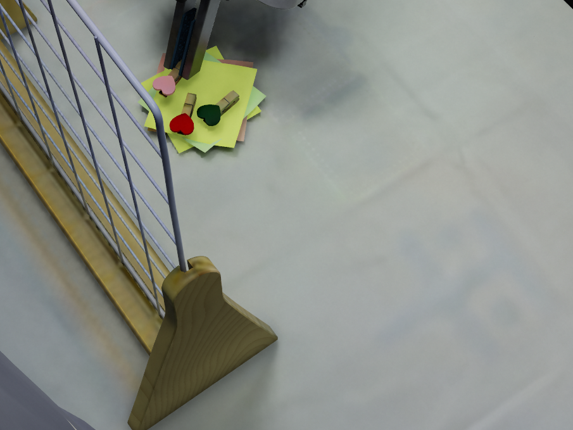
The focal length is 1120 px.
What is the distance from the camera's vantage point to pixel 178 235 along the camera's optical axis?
60.5cm

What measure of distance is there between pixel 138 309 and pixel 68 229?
86 mm

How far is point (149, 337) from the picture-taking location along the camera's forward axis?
2.677 feet

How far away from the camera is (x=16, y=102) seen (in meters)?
0.864

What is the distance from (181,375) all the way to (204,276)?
13.5 centimetres

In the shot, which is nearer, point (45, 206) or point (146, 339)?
point (146, 339)

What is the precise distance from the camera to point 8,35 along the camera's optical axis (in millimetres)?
712

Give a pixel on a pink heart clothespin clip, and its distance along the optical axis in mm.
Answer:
(166, 88), 897 mm

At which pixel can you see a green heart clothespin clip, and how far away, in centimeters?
(213, 110), 90.3 centimeters

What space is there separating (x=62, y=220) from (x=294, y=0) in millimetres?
242

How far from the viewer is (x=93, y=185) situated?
0.869 meters

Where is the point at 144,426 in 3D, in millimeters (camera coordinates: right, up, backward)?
(-101, -151, -800)

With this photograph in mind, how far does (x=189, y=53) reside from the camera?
89.0 centimetres

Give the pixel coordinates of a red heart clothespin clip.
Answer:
[186, 123]

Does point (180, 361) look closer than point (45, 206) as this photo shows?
Yes

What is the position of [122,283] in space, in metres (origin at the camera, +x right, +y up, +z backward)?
(-0.122, -0.051, -0.834)

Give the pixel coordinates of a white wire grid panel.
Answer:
(131, 77)

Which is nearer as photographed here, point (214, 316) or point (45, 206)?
point (214, 316)

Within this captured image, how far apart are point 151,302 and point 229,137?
6.31 inches

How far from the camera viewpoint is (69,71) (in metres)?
0.604

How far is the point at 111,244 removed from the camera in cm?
84.5
